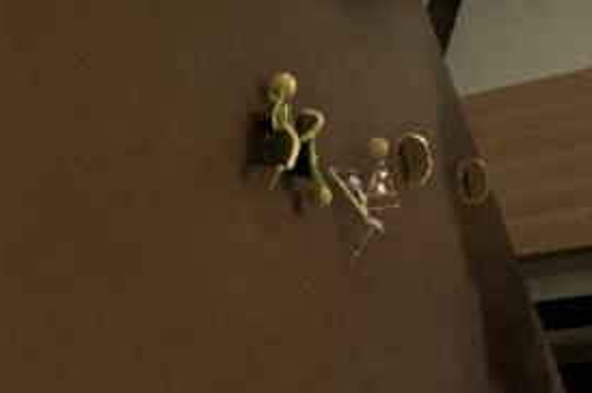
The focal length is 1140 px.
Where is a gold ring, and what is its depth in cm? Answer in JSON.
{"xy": [418, 145], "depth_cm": 41.6}
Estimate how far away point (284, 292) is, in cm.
31.1
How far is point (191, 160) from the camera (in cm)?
27.6
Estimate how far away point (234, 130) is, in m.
0.299
